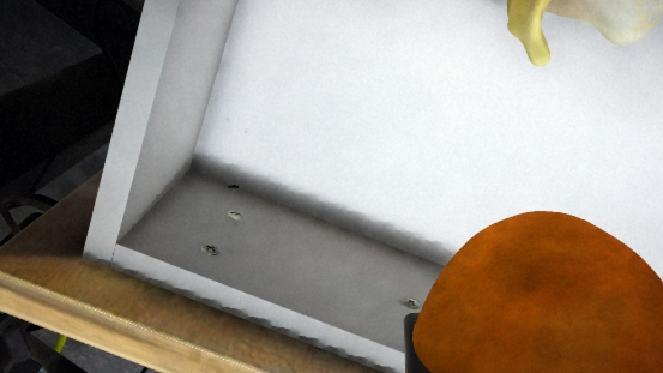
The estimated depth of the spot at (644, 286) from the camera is 0.13 m.
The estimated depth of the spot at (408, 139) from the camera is 0.40 m.
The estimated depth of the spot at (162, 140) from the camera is 0.34 m.
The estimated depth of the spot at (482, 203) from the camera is 0.40 m.
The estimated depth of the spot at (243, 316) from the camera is 0.34 m.
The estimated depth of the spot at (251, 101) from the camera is 0.40 m.
